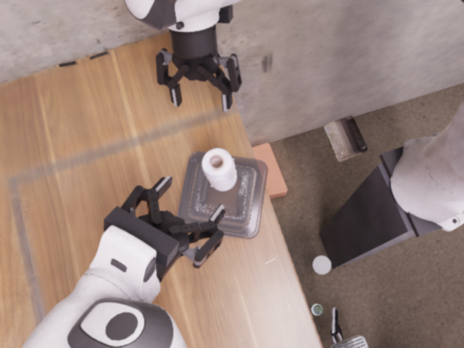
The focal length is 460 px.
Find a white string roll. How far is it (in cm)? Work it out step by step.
Position in the image: (219, 164)
Opposite edges: (205, 176), (234, 162)
Apparent size = √((234 − 205)² + (176 − 162)²) = 32 px
True size ≈ 5.0 cm
Depth = focal length × true size ÷ apparent size = 460 × 5.0 ÷ 32 = 71.9 cm
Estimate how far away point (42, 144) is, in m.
0.94
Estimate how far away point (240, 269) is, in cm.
85.3
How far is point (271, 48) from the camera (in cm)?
119.3
